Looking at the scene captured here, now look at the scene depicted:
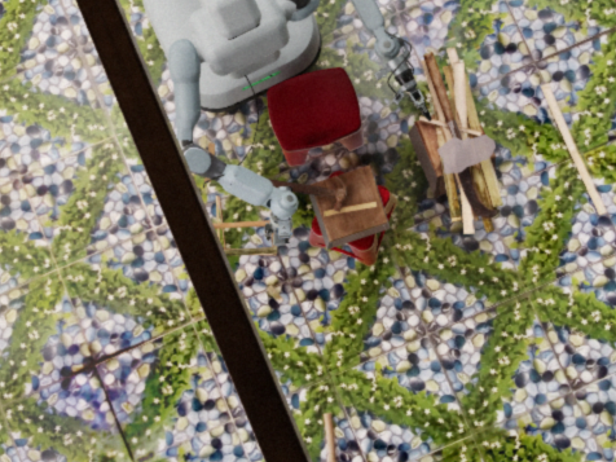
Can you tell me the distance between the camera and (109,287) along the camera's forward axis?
4.820 meters

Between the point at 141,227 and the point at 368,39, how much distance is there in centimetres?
116.3

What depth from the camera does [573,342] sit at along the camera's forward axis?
15.261 ft

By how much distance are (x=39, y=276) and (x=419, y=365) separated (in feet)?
5.013

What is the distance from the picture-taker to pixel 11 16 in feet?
16.521

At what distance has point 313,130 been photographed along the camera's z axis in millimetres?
4575

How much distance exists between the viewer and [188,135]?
4199 mm

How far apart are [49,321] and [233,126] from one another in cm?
105.4

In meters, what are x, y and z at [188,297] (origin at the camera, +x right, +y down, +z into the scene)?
(-0.465, 0.257, 4.791)

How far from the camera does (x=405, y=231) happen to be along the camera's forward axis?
15.643 feet

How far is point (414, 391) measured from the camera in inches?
183.72

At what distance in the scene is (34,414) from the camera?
4762 mm

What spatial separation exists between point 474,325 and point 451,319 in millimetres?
90

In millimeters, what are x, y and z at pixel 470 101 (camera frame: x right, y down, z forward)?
(596, -475, 4548)
